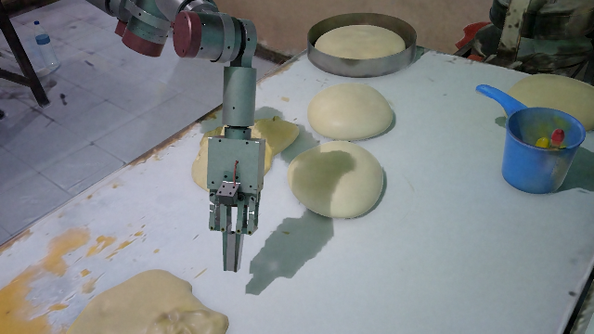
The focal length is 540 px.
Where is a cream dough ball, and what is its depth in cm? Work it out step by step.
Location: (362, 108)
Opposite edges: (307, 111), (391, 111)
Size in the image = 391 - 307 = 84 px
True size ≈ 19.9 cm
Distance from the camera = focal length · true size / size in the image = 540 · 19.9 / 84 = 127.9 cm
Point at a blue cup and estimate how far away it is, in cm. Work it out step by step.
Location: (533, 134)
Opposite edges: (506, 181), (532, 107)
Size in the image = √((532 - 506)² + (181 - 107)²) = 78 px
True size ≈ 15.9 cm
Distance from the camera = focal length · true size / size in the image = 540 · 15.9 / 78 = 110.1 cm
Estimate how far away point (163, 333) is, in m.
0.827
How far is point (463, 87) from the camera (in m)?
1.405
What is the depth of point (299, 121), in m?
1.321
